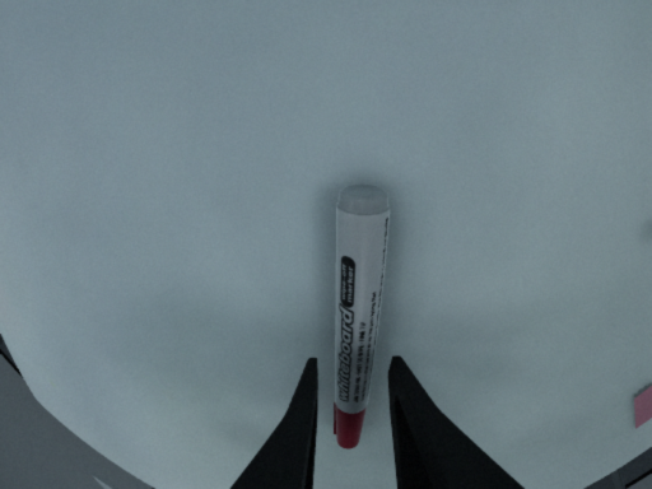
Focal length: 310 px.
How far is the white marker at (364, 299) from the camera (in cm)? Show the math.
Real span ~ 1.5 cm
Endpoints: (336, 299), (381, 299)
Apparent span = 381 - 336 = 45 px
Distance from the camera = focal length * real span / apparent span = 310 * 1.5 / 45 = 10.3 cm
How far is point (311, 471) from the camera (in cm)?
9.1
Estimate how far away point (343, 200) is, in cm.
8.9
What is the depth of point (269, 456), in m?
0.07
